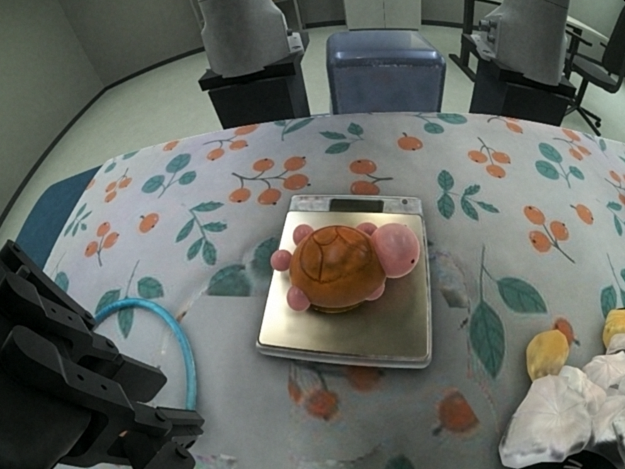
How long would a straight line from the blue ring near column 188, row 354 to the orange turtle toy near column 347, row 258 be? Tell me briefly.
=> Roughly 12.3 centimetres in a straight line.
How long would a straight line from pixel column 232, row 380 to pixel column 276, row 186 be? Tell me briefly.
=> Roughly 16.4 centimetres in a straight line.
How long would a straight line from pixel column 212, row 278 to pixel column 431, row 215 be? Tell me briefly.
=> Roughly 17.4 centimetres in a straight line.
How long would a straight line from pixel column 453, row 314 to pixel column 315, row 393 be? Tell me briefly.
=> Roughly 9.9 centimetres in a straight line.
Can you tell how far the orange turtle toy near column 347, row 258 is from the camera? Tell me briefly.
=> The depth is 14.3 centimetres.
